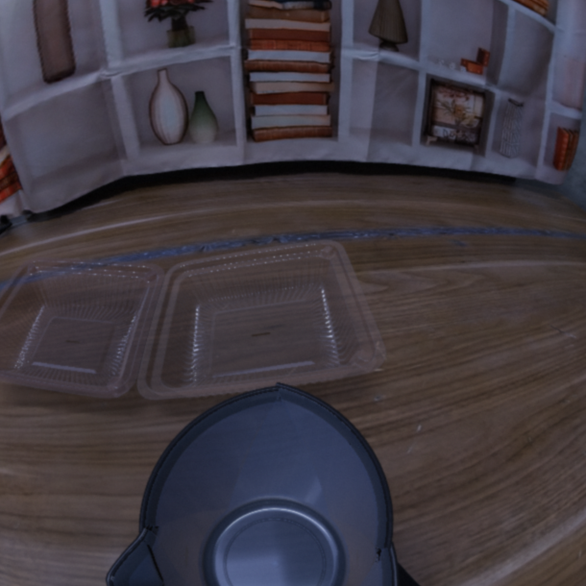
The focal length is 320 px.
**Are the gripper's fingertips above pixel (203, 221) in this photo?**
No.

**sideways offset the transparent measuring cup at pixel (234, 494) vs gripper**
About 0.6 inches left.

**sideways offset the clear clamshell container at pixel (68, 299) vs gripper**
About 7.7 inches left.

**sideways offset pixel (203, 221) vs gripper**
About 3.8 inches left.

